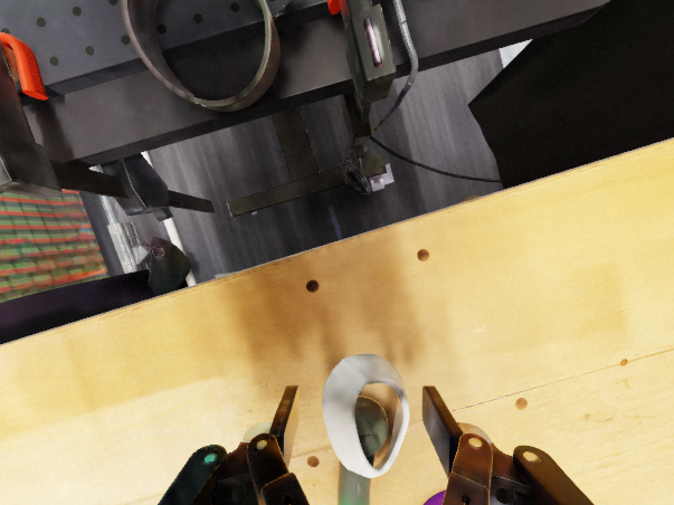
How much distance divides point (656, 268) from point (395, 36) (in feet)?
0.803

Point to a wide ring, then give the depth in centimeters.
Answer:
(142,2), 15.0 centimeters

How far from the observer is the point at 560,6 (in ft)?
0.569

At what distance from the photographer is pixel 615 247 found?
0.566ft

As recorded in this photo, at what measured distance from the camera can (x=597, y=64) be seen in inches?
21.01

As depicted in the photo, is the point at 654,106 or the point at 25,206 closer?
the point at 654,106

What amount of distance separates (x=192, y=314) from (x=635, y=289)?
31.2 cm

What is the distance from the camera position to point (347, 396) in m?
0.125

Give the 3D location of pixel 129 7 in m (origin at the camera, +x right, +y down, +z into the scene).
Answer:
(-0.116, -0.137, 0.142)

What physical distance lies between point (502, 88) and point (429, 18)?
841 mm

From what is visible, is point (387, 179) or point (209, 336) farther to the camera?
point (387, 179)

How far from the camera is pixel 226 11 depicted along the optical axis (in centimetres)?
16.7

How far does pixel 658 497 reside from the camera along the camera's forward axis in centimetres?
18.9

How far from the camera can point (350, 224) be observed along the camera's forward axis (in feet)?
3.376

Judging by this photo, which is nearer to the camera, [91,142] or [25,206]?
[91,142]

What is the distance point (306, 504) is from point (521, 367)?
0.577ft

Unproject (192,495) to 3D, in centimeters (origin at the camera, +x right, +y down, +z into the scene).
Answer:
(-4.7, 8.0, 8.5)

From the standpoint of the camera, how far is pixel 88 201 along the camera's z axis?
1043 mm
